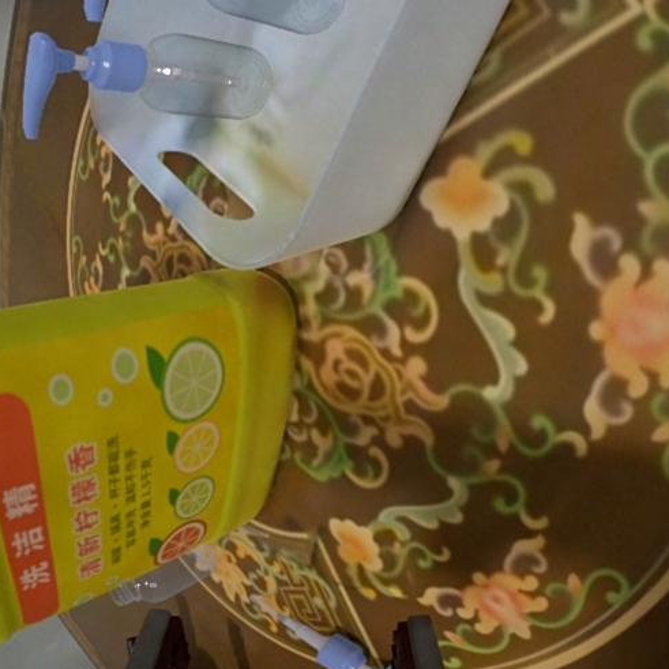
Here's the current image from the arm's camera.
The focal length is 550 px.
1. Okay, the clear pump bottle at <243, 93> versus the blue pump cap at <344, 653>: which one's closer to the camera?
The clear pump bottle.
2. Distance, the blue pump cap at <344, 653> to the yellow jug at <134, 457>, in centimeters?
16.6 cm.
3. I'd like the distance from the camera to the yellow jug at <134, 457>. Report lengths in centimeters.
18.9 cm.
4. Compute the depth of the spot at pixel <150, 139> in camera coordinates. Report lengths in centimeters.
21.8 cm.
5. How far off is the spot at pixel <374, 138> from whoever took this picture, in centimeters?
14.6 cm.
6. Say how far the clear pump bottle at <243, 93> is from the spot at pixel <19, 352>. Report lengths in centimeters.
14.1 cm.
